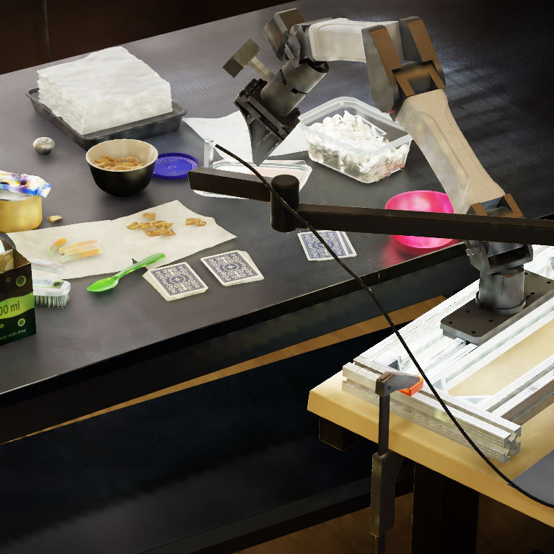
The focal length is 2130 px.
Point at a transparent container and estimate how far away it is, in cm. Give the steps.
Position in the image: (378, 162)
Edges: (301, 114), (405, 161)
Apparent span = sqrt((405 - 301)**2 + (161 - 114)**2) = 114 px
Actual span ~ 18.9 cm
Depth = focal length * actual span / apparent span = 2130 * 18.9 / 114 = 353.1 cm
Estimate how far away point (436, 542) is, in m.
3.22
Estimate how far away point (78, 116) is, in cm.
351.6
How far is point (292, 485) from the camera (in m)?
3.22
